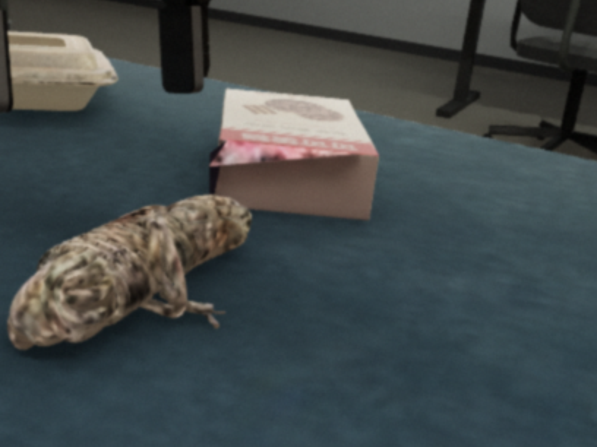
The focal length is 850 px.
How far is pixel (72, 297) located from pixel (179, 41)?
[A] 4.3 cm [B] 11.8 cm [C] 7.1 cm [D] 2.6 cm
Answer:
B
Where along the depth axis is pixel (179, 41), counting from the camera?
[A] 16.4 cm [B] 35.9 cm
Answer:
B
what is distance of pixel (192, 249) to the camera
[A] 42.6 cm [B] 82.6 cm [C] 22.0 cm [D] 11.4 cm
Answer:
A
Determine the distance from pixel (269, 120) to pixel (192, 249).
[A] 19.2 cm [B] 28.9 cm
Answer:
A
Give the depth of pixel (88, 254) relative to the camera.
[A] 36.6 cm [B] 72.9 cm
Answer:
A
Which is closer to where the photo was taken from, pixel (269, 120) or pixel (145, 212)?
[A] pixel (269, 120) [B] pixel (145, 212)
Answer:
B
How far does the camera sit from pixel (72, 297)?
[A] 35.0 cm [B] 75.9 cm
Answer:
A
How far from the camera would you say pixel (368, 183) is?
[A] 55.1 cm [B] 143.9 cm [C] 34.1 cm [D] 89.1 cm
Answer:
A
